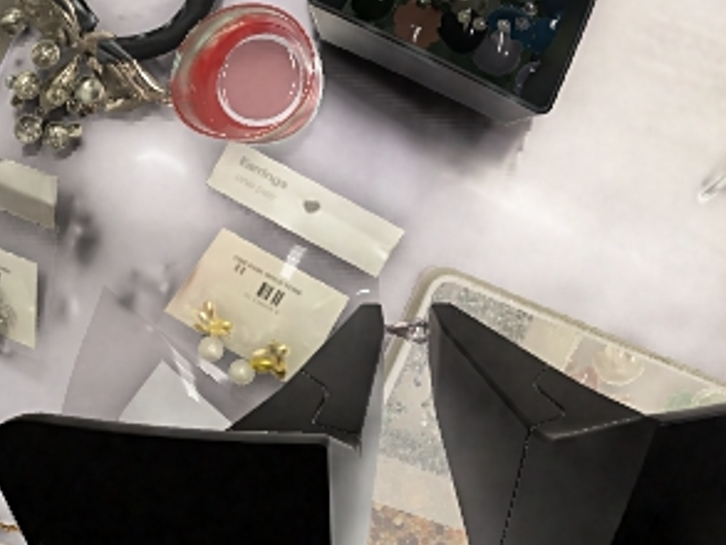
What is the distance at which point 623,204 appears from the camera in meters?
0.18

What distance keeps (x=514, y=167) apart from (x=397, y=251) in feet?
0.15

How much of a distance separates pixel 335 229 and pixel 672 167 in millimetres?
120

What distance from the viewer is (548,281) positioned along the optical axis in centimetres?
18.3

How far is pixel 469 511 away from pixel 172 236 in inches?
5.26

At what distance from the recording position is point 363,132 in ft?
0.58

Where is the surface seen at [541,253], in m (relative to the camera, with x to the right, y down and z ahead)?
(0.059, -0.005, 0.182)

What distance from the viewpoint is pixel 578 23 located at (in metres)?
0.14

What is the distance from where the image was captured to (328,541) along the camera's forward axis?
0.138 feet

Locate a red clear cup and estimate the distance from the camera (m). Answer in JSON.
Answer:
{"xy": [268, 90], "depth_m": 0.173}

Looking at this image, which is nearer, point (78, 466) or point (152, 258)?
point (78, 466)

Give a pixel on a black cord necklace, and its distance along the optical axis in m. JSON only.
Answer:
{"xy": [120, 78], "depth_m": 0.164}

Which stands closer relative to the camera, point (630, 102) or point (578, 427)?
point (578, 427)

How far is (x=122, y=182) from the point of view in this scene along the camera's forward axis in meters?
0.18

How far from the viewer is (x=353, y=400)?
7.0 cm

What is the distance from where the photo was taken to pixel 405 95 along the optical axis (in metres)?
0.18

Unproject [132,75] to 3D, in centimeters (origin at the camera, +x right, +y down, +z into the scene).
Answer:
(-7.3, -6.1, 16.3)

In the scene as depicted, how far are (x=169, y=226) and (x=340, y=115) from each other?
6.7 centimetres
